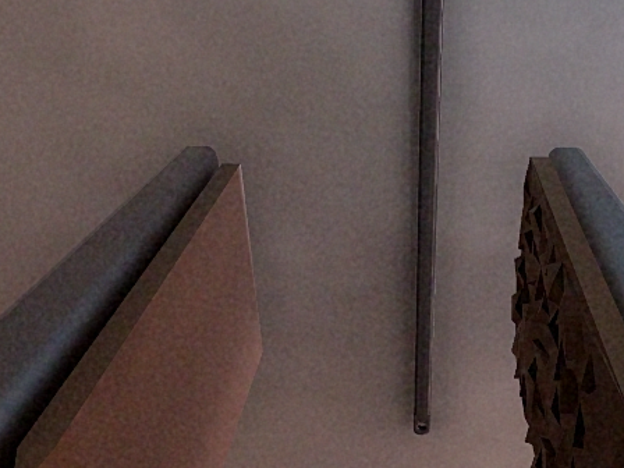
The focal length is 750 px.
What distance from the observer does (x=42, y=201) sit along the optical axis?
0.122m

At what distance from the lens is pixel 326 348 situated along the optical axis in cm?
12.6

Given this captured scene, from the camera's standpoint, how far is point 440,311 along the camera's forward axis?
0.120 metres

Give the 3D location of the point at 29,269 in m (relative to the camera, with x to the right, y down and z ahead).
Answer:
(-0.044, 0.006, 0.127)

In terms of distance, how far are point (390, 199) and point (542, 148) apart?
0.024m

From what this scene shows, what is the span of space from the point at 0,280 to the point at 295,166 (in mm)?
53

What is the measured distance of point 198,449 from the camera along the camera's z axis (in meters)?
0.066

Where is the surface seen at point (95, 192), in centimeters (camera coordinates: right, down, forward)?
(-3.2, -0.6, 12.0)

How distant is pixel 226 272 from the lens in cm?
7.7

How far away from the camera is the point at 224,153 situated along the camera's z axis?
114mm

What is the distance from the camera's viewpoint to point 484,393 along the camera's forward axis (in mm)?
125

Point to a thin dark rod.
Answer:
[424,268]

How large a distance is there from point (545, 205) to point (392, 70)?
0.142 ft

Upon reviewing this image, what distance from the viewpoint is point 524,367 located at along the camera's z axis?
3.04 inches

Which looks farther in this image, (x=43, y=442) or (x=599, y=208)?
(x=599, y=208)

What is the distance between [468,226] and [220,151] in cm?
3.8
